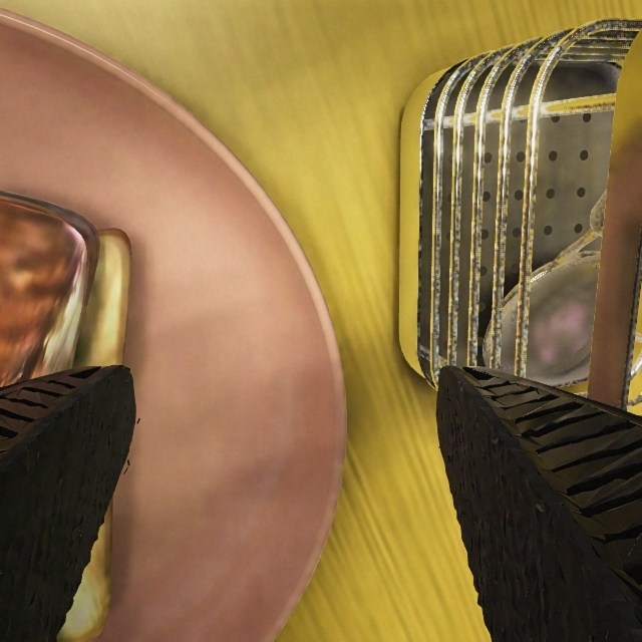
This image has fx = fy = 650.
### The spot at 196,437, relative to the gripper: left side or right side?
Left, no doubt.

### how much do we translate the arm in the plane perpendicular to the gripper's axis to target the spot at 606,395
Shift 0.056 meters to the right and 0.013 meters down.

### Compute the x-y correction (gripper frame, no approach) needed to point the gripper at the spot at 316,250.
To line the gripper up with the spot at 316,250 in its own frame, it should move 0.004 meters to the right and 0.015 meters down.

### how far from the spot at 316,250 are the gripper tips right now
About 0.109 meters straight-line.

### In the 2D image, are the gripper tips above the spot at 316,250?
No.

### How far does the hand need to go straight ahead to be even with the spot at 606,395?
Roughly 0.019 meters ahead of the tips.

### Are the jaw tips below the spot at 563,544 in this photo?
No.

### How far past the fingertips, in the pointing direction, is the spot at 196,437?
About 0.083 meters.

